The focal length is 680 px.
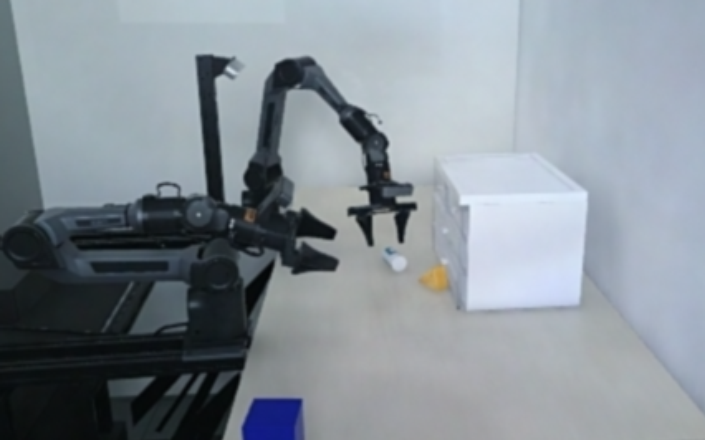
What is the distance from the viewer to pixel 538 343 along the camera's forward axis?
3.924 feet

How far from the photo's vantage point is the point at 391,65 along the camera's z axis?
2.10 metres

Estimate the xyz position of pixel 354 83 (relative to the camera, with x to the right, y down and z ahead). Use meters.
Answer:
(0.009, -0.425, 2.118)

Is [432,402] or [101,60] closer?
[432,402]

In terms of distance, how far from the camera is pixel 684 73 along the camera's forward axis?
100.1 centimetres

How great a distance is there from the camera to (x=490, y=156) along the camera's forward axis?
156.9 centimetres

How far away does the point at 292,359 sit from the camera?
3.860 feet

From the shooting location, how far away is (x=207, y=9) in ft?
6.76

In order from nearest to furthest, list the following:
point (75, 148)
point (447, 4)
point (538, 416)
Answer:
1. point (538, 416)
2. point (447, 4)
3. point (75, 148)

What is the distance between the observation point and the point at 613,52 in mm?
1286

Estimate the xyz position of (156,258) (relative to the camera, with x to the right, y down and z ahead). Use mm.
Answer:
(-311, 62, 1126)

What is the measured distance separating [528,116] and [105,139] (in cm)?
130.4

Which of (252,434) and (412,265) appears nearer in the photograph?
(252,434)

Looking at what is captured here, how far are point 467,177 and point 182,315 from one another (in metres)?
1.34

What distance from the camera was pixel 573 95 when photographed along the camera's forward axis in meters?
1.54

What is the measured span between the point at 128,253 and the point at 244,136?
1091 mm

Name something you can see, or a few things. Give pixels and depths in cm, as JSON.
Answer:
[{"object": "blue cube", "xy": [265, 434], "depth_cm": 79.6}, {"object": "white drawer cabinet", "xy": [498, 224], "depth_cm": 127.5}]

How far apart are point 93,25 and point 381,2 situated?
0.86 metres
